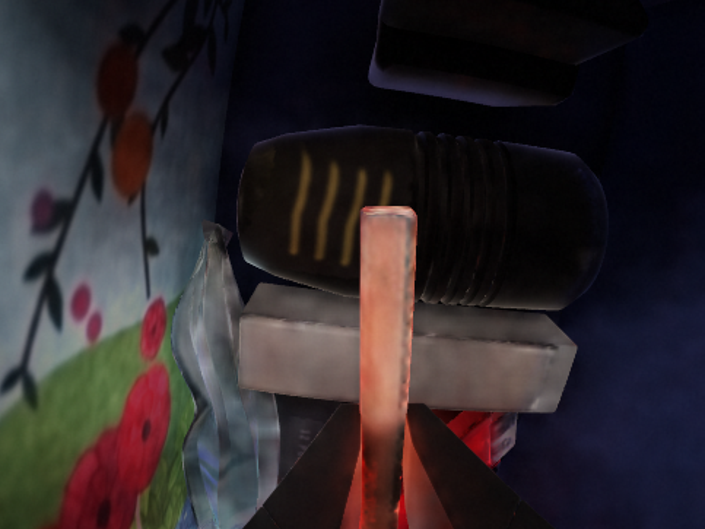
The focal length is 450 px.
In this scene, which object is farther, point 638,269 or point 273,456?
point 273,456

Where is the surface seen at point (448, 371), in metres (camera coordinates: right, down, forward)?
(0.027, 0.030, 0.121)

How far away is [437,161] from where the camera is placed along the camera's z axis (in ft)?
0.346

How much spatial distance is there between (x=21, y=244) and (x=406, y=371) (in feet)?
0.213

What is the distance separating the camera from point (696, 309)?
9.0 cm

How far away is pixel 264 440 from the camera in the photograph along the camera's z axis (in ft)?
0.501

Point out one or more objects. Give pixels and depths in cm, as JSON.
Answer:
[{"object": "salmon-pink stick", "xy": [384, 265], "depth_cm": 7.0}]

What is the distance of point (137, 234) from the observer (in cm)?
9.4

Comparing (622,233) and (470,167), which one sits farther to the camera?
(622,233)

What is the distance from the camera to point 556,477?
0.140 meters

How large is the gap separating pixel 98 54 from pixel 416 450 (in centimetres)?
8.3

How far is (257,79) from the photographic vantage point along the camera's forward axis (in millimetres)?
136

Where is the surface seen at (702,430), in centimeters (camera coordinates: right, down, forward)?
(8.2, 4.0, 7.9)

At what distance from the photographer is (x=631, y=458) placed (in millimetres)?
104

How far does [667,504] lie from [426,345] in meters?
0.079

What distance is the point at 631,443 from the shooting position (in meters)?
0.105

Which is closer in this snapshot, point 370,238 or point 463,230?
point 370,238

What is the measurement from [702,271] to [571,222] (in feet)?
0.124
